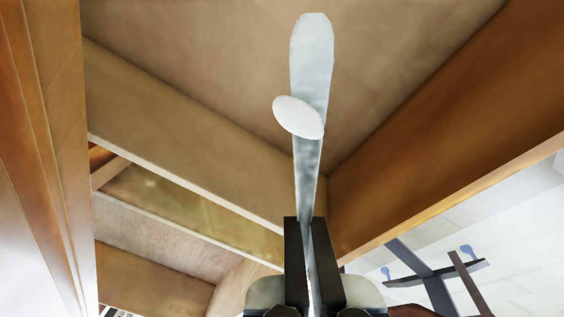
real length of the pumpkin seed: 19 mm
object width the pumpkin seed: 11 mm
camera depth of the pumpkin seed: 63 mm
